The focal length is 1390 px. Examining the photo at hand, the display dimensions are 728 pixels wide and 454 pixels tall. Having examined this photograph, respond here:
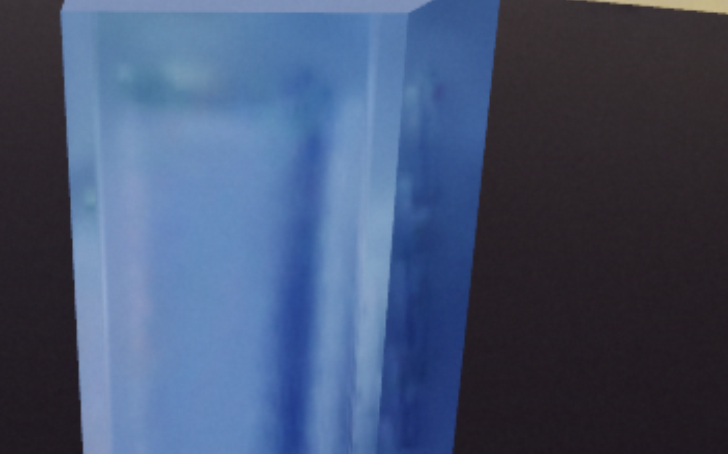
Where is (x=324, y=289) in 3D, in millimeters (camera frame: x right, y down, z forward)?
(-4, 6, 125)

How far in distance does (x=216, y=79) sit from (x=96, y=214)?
1.5 centimetres

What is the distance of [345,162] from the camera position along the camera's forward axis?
0.119 m

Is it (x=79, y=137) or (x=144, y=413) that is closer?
(x=79, y=137)

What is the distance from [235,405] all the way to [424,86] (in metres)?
0.034

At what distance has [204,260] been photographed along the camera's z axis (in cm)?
12.2

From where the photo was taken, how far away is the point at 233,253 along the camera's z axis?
0.122m

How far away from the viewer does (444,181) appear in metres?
0.127

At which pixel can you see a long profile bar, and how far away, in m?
(324, 272), 0.124 m

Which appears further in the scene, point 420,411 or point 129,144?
point 420,411

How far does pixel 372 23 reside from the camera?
0.112 m

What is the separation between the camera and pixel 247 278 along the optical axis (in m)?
0.123

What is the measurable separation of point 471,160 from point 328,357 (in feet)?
0.072

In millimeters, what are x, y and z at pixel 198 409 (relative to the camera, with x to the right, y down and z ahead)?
(-15, 17, 129)

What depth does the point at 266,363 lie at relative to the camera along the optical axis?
0.419 feet

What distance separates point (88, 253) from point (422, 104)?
0.032m

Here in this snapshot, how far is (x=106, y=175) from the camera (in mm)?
118
